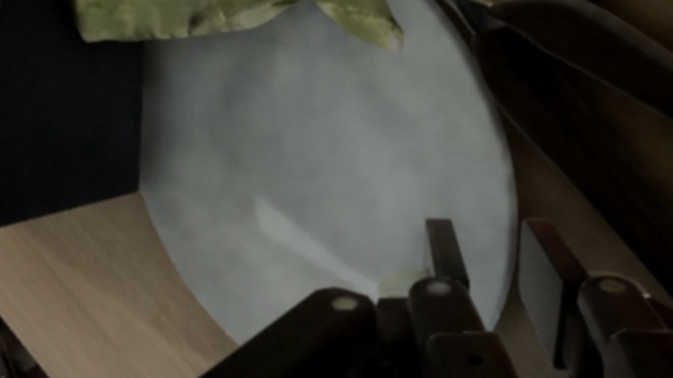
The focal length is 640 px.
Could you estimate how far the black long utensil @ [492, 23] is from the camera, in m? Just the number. 0.161
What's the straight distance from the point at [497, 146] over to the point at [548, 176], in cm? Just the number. 2.4
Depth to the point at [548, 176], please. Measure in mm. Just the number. 178
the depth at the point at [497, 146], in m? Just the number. 0.165
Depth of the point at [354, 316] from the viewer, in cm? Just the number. 11.4
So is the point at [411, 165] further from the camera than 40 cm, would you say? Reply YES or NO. NO
